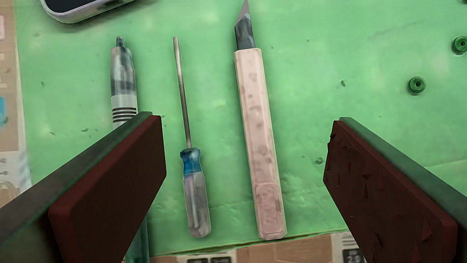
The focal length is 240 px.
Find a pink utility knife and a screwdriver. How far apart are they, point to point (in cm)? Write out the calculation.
Pink utility knife: pixel (265, 169), depth ≈ 14.0 cm
Screwdriver: pixel (194, 182), depth ≈ 13.8 cm
Gap in the image plane ≈ 4.2 cm
Depth gap = 14.0 - 13.8 = 0.2 cm
Straight-line distance = √(gap in the image plane² + depth gap²) = √(4.2² + 0.2²) = 4.2 cm
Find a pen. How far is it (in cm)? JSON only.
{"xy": [123, 92], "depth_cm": 14.2}
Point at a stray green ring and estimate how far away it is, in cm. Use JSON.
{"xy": [456, 47], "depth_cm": 15.1}
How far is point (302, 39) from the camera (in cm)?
15.5
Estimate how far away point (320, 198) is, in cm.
15.0
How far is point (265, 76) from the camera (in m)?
0.15
